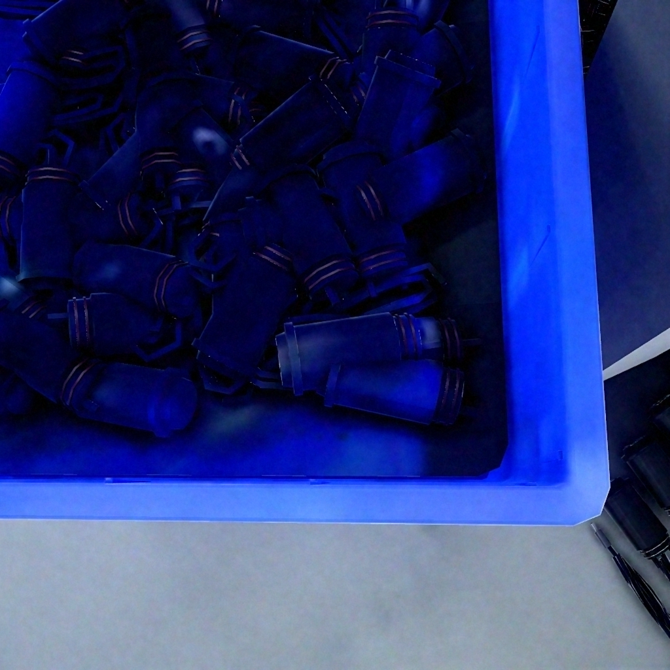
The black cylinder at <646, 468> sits 827 mm from the camera.
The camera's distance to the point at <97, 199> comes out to 495 mm.
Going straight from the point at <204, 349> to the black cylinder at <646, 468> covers 574 mm.
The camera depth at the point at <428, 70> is 481 mm.
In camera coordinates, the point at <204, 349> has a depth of 466 mm.
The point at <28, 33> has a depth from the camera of 533 mm.
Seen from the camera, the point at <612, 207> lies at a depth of 460 mm.
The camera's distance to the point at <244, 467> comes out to 481 mm.
